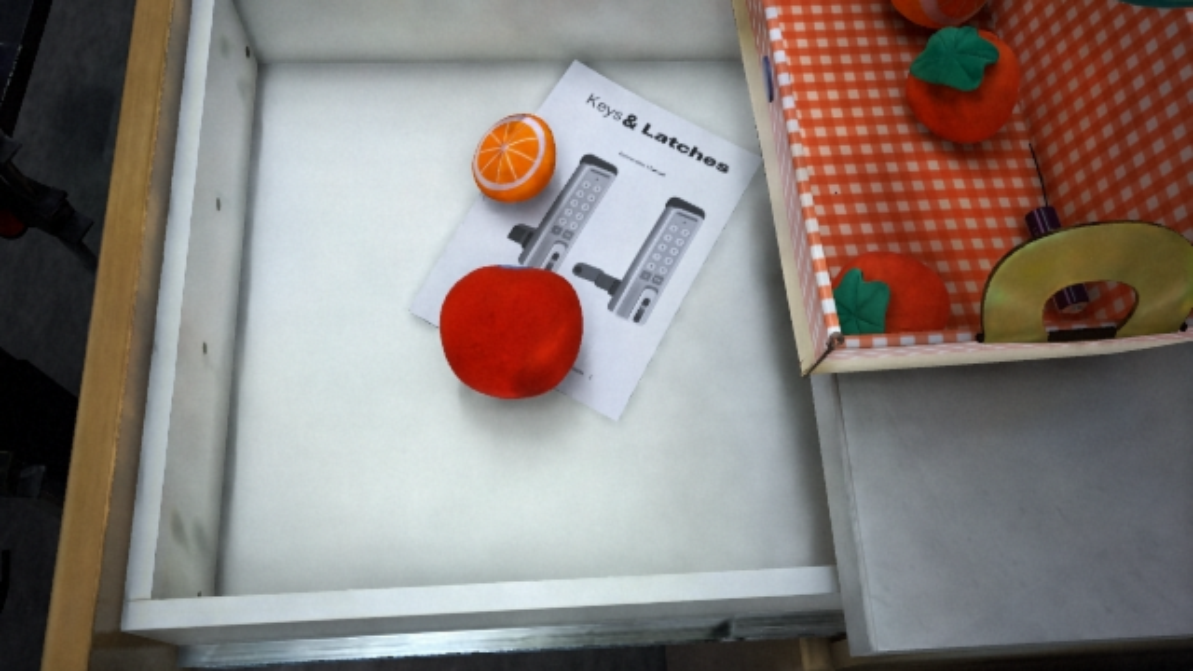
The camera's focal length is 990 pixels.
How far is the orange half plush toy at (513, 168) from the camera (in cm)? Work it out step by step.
Physical size ≈ 5.6 cm
Opposite edges: (513, 115), (513, 203)
Size in pixels = 203 - 115 = 88 px
Depth = focal length * physical size / size in pixels = 990 * 5.6 / 88 = 63.0 cm
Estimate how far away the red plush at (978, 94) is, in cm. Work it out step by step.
Physical size ≈ 5.1 cm
Opposite edges: (920, 52), (1010, 117)
Size in pixels = sqrt((1010 - 920)^2 + (117 - 52)^2) = 111 px
Depth = focal length * physical size / size in pixels = 990 * 5.1 / 111 = 45.5 cm
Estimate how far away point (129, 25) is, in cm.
153.6
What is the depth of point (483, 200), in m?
0.632
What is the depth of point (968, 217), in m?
0.468
